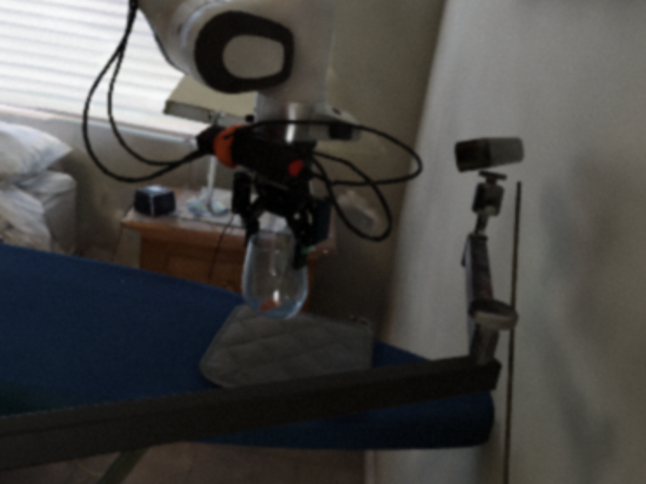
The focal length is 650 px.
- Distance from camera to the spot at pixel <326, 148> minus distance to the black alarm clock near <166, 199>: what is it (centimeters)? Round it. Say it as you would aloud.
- Thirty-two centimetres.
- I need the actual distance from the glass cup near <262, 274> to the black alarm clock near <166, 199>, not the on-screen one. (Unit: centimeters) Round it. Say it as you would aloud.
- One hundred twenty-one centimetres.
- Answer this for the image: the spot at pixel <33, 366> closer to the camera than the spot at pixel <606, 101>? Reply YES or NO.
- NO.
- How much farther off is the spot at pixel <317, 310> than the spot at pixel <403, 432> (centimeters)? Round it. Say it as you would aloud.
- One hundred seventy-two centimetres.
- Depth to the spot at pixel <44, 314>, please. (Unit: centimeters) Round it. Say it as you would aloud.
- Ninety centimetres.
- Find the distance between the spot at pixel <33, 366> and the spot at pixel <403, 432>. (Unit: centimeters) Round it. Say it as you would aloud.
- Forty-six centimetres.
